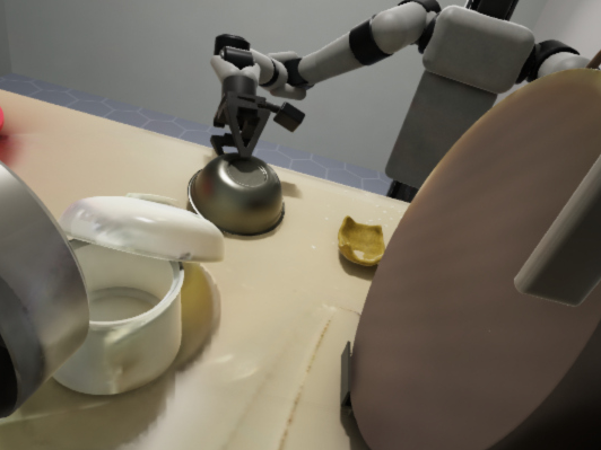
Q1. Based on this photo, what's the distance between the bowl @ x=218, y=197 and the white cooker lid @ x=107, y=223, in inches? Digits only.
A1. 9

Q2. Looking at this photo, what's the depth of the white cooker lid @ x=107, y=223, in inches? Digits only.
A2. 15

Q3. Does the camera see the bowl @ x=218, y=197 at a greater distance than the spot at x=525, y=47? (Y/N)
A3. N.

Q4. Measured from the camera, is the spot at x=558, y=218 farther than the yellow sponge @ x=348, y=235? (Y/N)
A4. N.

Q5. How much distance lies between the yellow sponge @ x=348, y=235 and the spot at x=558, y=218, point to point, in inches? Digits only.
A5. 20

